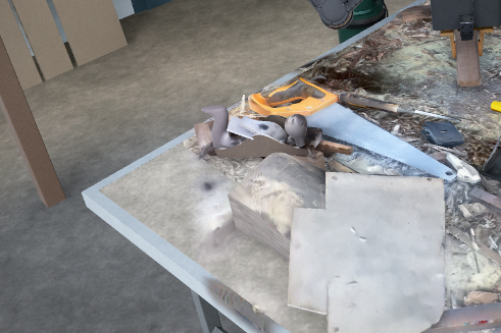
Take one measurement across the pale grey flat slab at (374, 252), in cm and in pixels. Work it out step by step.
True size: about 23.3 cm
Opposite edges: (289, 252), (444, 252)
Apparent size = 444 - 289 = 155 px
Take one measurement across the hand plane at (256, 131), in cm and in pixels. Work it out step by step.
True size: about 22.0 cm
Opposite edges: (211, 131), (322, 131)
Apparent size = 322 - 211 = 111 px
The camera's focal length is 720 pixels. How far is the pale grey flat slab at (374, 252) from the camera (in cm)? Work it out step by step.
Depth = focal length * true size / apparent size = 720 * 23.3 / 155 = 108.2 cm
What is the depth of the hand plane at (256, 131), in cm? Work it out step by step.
Depth = focal length * true size / apparent size = 720 * 22.0 / 111 = 142.7 cm
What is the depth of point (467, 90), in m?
1.531
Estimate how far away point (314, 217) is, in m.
1.143
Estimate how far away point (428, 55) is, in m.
1.673
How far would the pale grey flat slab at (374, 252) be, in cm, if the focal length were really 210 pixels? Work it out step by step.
Depth = focal length * true size / apparent size = 210 * 23.3 / 155 = 31.6 cm
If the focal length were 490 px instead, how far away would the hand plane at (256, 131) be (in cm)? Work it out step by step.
Depth = focal length * true size / apparent size = 490 * 22.0 / 111 = 97.1 cm
